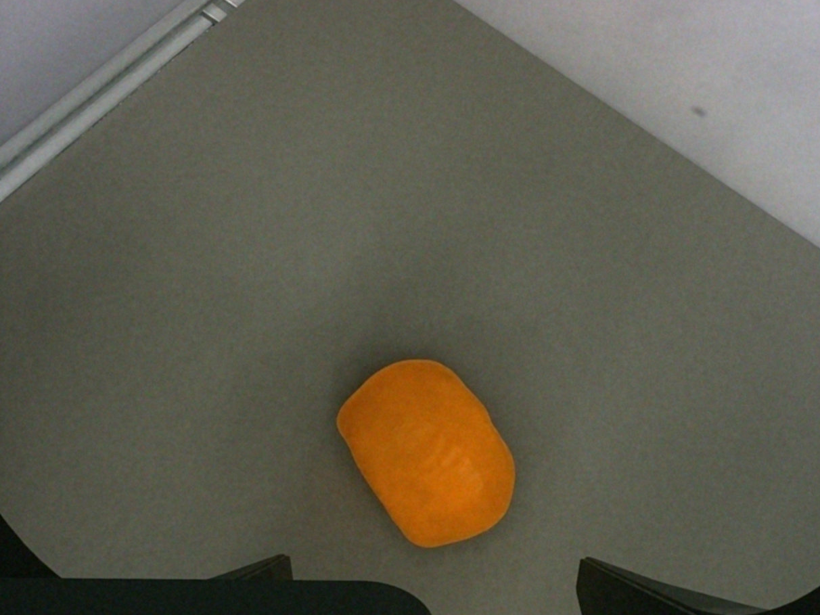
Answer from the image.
Please give the horizontal and the vertical move that line up the jaws with pixel (517, 128). Report lengths in millimeters. Just the number. Count right and up as positive. (+56, +53)
Determine if the end effector, advanced 40 millimetres along its pointing direction, would still be short of the orange fake food. yes
Depth reading at pixel (517, 128)? Report lengths in millimeters. Just the number. 412
